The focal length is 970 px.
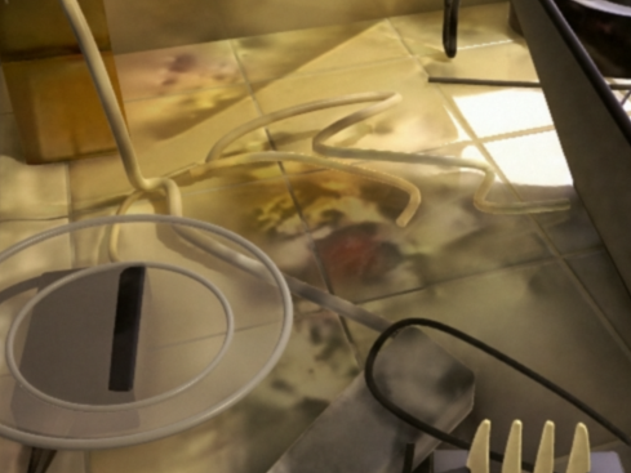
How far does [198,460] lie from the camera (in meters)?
0.526

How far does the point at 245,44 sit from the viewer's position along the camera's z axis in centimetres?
90.8

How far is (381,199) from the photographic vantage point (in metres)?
0.700

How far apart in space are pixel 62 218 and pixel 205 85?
0.662 ft

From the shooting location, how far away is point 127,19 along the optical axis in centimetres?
88.6

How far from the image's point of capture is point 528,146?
0.745 meters

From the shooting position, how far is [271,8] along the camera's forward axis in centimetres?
91.0

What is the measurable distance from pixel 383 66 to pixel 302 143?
5.64 inches

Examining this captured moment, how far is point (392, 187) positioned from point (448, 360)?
8.30 inches

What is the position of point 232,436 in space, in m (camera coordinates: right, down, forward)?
(-0.043, 0.107, 0.537)

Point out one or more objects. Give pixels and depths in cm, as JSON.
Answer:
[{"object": "clear plastic plate", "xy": [209, 282], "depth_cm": 59.3}, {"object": "black rectangular bar", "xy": [127, 339], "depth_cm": 55.7}]

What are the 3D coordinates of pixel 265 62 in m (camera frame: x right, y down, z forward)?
(-0.045, -0.158, 0.877)

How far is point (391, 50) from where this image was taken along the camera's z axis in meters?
0.884

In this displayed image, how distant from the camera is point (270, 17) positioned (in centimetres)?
91.5

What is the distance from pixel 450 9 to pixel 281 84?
16.2cm
